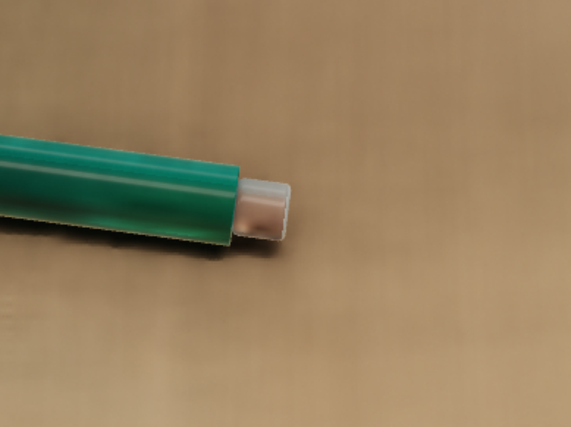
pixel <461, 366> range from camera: 0.841 m
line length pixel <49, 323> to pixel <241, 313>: 0.038 m
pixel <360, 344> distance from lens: 0.842 m
